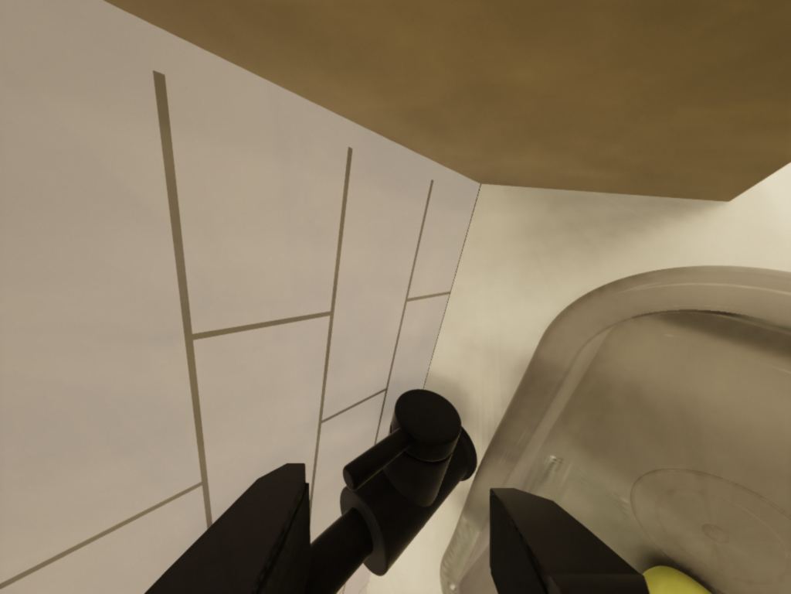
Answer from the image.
the tap lever ahead of fingertips along the gripper's pointing direction ... 31 millimetres
the spot at x=605, y=357 ahead of fingertips along the gripper's pointing direction ... 68 millimetres
the spot at x=697, y=425 ahead of fingertips along the gripper's pointing direction ... 52 millimetres
the spot at x=533, y=490 ahead of fingertips along the gripper's pointing direction ... 101 millimetres
